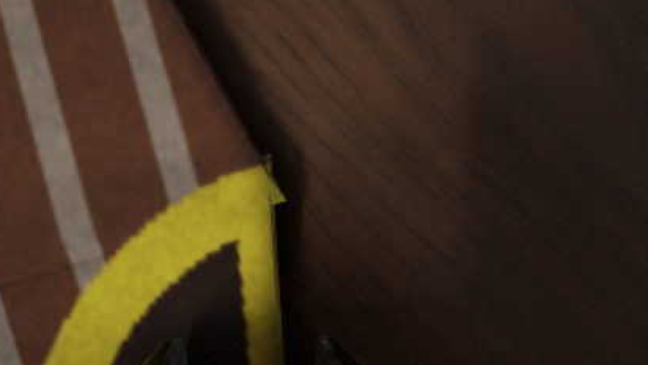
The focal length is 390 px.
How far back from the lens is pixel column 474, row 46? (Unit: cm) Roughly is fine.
12
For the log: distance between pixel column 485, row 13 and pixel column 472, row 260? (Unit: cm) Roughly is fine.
7
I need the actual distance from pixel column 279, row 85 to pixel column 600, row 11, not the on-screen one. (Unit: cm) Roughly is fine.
9
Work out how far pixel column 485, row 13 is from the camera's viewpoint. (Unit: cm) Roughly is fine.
12
